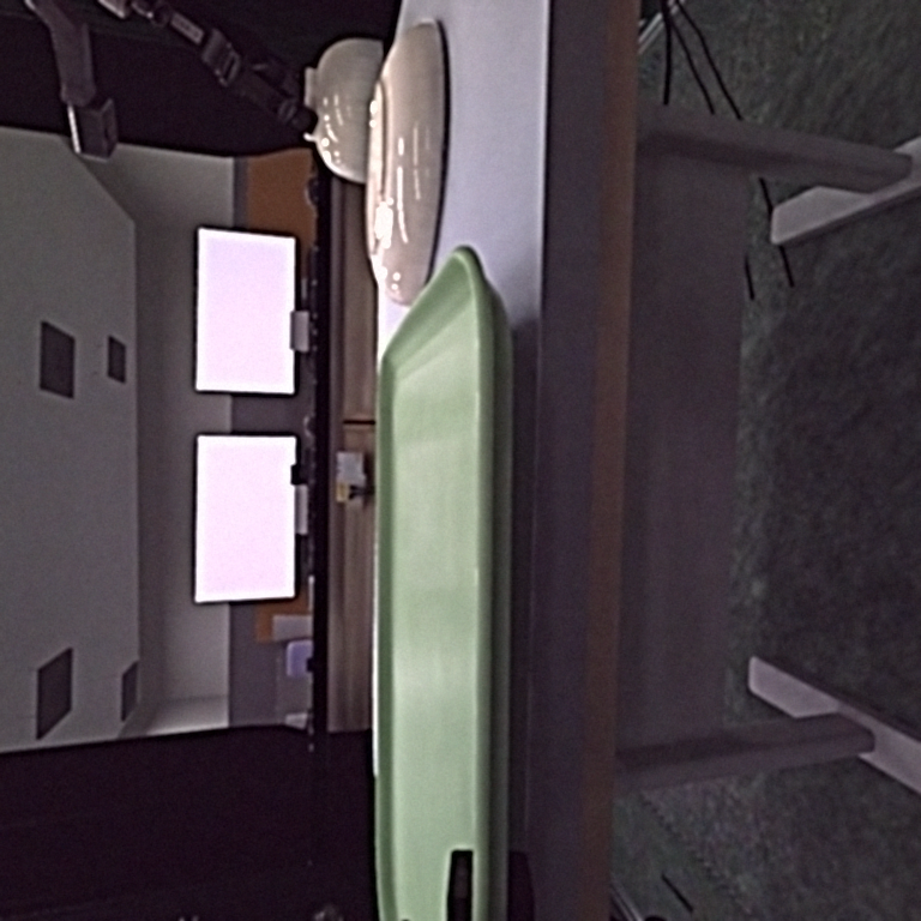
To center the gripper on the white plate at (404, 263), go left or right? left
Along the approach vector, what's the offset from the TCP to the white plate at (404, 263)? 19.1 cm
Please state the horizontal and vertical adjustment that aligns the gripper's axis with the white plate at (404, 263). left by 5.0 cm; up by 24.3 cm
